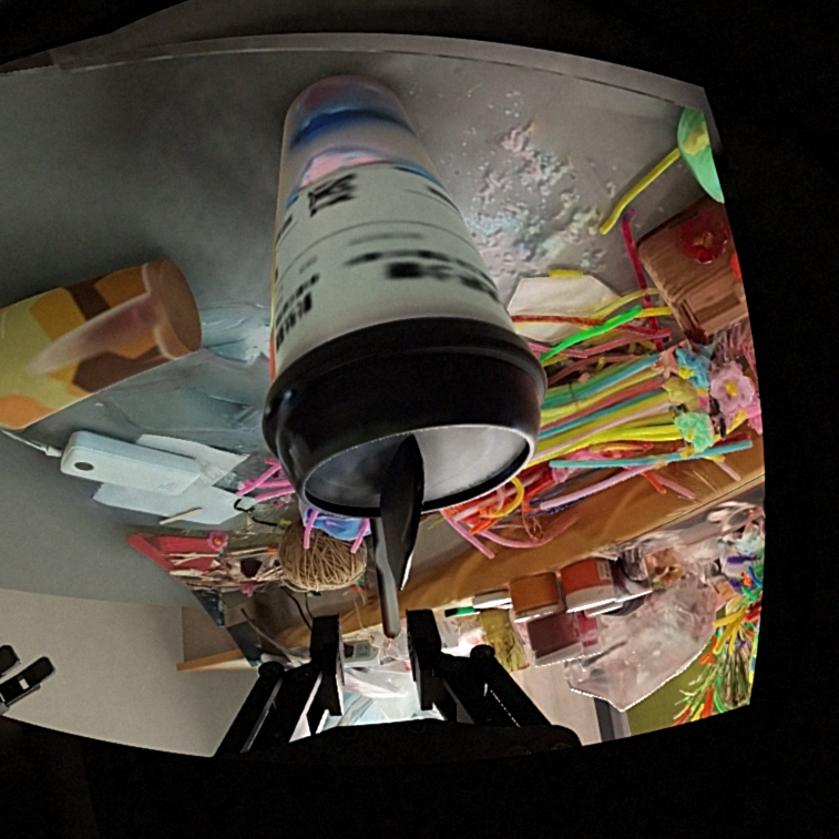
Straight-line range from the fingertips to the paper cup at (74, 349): 22.3 cm.
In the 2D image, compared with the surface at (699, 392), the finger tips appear lower.
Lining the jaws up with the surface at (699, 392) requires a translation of 22.8 cm right and 4.1 cm up.
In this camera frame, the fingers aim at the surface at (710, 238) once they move up.
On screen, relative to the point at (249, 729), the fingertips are higher.
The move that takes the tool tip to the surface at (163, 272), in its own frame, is 11.1 cm left, 11.2 cm up and 15.6 cm forward.
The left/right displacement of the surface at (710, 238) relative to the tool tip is 19.4 cm right.
